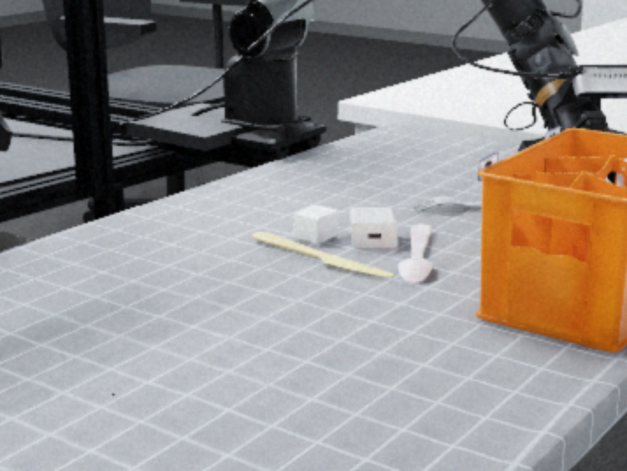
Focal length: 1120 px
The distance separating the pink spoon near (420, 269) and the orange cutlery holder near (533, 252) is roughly 16 centimeters.
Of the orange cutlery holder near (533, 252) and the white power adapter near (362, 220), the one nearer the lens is the orange cutlery holder.
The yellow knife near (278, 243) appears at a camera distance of 112 centimeters.
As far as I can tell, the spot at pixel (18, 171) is 141 centimeters from the camera.
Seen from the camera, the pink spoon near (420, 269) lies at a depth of 105 centimeters.
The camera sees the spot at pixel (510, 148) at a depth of 150 centimeters.
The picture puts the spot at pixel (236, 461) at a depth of 74 centimeters.
